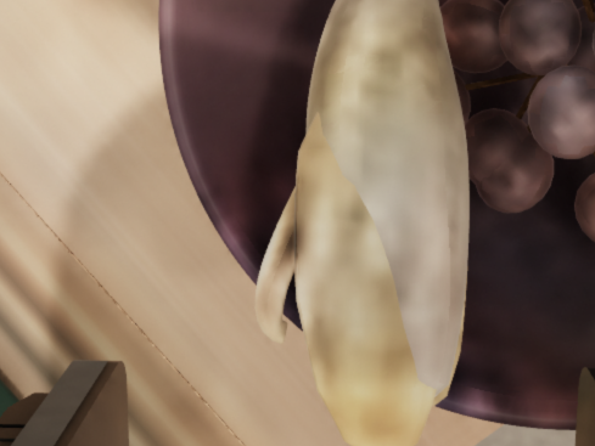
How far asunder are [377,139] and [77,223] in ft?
0.407

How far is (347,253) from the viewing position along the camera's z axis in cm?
19.9

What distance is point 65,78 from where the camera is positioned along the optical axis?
0.289 meters

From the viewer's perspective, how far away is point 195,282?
0.295 metres

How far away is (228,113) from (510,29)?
0.213ft

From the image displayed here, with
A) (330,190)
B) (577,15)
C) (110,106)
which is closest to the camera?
(330,190)

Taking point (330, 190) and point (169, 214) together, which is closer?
point (330, 190)

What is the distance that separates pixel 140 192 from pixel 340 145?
3.98 inches

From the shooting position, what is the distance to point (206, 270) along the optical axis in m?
0.293

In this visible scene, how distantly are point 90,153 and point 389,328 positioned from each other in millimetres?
129

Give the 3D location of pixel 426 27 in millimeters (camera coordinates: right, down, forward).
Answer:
(27, -41, 214)

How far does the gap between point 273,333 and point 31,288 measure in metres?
0.121

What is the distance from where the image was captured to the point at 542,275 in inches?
9.64

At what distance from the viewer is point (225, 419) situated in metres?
0.303

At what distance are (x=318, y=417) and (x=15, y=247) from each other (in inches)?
3.93

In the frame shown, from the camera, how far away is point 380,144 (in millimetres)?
203

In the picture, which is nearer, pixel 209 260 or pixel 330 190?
pixel 330 190

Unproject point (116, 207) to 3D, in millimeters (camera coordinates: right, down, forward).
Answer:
(-51, -4, 295)

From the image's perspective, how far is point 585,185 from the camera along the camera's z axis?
234 mm

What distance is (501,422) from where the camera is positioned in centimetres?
21.6

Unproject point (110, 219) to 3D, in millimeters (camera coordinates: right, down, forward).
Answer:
(-53, -1, 296)

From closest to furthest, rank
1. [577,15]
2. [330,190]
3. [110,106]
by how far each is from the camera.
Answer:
[330,190]
[577,15]
[110,106]
